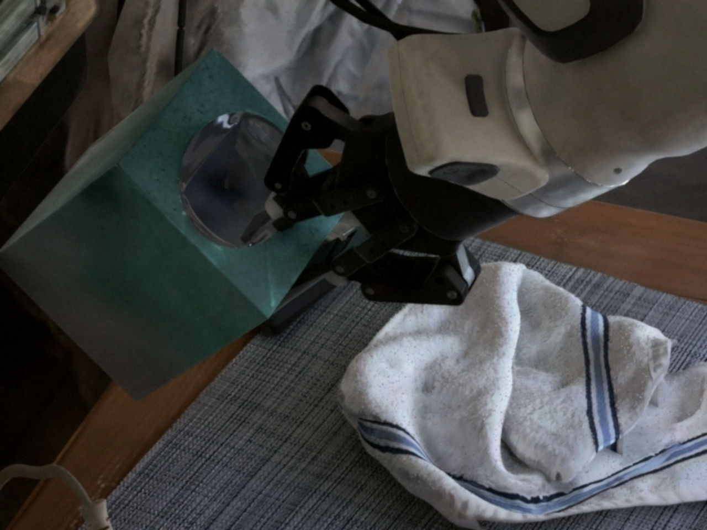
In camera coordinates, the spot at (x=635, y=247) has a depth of 1.71 m.
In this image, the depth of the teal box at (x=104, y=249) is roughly 1.38 m.
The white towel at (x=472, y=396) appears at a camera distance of 1.54 m.
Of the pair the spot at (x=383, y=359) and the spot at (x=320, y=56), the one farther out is the spot at (x=320, y=56).
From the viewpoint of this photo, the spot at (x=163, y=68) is 2.03 m away.
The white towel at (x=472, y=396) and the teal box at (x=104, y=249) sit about 0.27 m from each other.
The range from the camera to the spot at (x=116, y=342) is 1.42 m.
